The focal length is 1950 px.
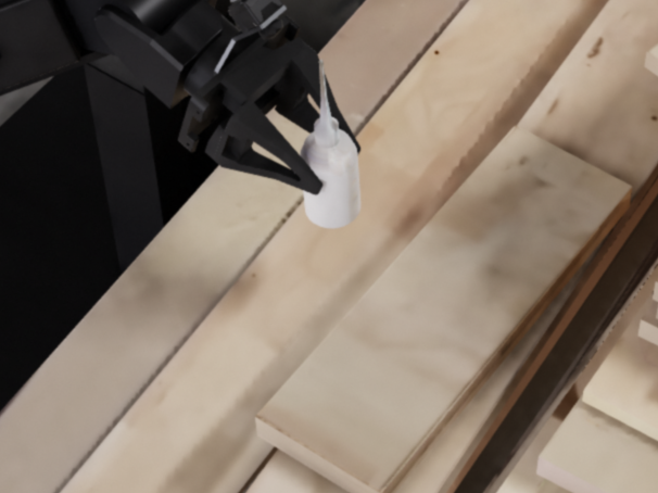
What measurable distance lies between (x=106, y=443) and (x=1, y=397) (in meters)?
0.773

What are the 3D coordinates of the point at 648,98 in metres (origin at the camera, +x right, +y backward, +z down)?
(0.243, -1.484, -0.113)

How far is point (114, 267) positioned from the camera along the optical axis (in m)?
2.240

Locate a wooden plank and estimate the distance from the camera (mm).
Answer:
(488, 236), 1378 mm

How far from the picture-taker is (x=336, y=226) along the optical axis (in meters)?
1.381

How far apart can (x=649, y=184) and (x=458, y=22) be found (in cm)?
26.0

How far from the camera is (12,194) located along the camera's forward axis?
90.89 inches

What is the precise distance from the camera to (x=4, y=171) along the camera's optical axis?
2.331 metres

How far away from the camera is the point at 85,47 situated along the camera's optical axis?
4.681 feet

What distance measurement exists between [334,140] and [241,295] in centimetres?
18.6

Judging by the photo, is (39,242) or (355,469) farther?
(39,242)

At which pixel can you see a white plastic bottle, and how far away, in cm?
(337,168), 133.7 cm

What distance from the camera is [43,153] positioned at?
7.699ft

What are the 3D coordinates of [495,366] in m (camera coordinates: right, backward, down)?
(0.113, -1.330, 0.082)

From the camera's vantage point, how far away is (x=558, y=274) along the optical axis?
135.4 cm

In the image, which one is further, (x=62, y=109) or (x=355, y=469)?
(x=62, y=109)

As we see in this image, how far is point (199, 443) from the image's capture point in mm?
1389

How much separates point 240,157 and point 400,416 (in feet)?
0.719

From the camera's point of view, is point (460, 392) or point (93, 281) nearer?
point (460, 392)
